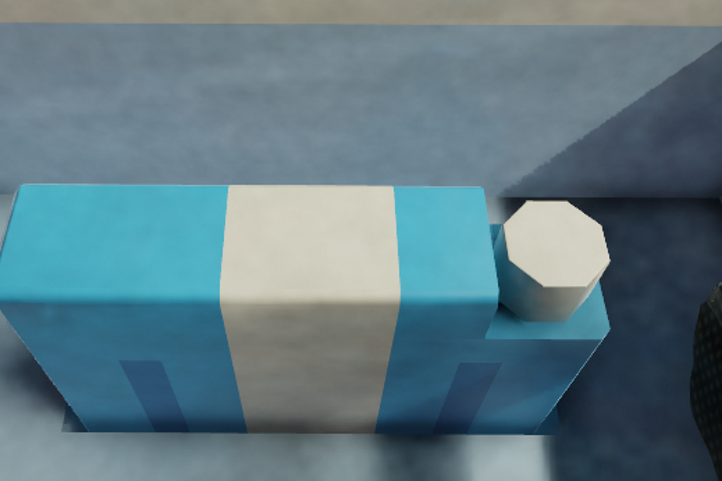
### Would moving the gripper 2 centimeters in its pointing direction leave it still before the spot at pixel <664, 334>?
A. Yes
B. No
A

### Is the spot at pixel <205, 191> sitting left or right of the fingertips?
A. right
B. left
B

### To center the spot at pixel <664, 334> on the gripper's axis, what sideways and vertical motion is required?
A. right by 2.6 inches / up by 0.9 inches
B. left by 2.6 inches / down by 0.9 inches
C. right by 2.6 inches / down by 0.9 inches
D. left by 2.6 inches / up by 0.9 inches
C

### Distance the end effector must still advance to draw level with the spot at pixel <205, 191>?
0.7 inches

